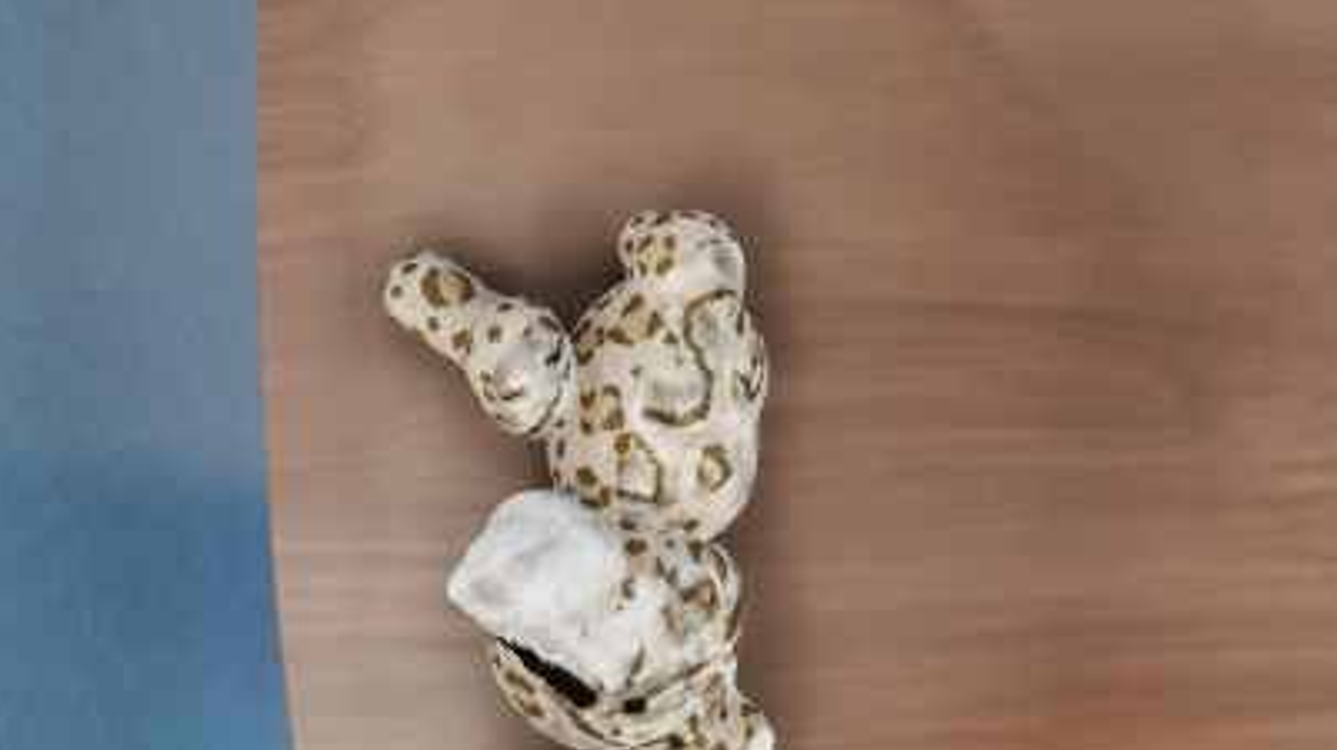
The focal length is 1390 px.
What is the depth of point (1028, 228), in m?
0.19
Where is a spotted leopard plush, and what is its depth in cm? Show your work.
Location: (578, 595)
Endpoints: (466, 550), (749, 489)
Apparent size = sqrt((749 - 466)^2 + (550 - 489)^2) = 289 px
Actual size: about 3.7 cm
Depth = focal length * actual size / apparent size = 1390 * 3.7 / 289 = 17.8 cm
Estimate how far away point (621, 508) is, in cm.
17.1
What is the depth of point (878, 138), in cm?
19.4
